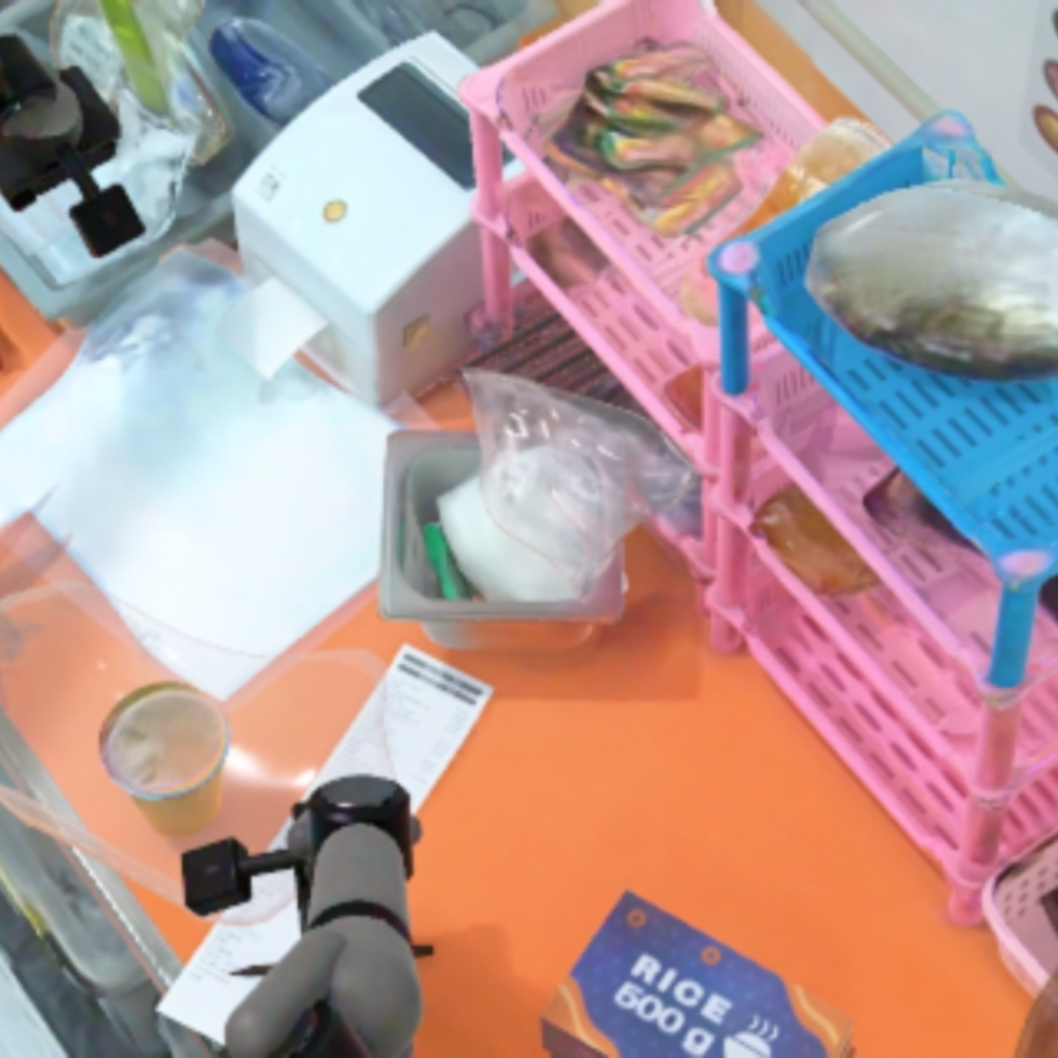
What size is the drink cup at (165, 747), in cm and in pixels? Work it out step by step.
Real span: about 11.7 cm
Edges: (165, 681), (165, 836)
Apparent span = 836 - 681 = 155 px
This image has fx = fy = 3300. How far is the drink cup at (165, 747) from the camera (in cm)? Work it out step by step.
Depth = focal length * real span / apparent span = 3300 * 11.7 / 155 = 249.1 cm
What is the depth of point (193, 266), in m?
2.602
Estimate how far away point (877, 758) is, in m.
2.387
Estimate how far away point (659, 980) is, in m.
2.138
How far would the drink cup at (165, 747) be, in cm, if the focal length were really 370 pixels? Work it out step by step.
Depth = focal length * real span / apparent span = 370 * 11.7 / 155 = 27.9 cm
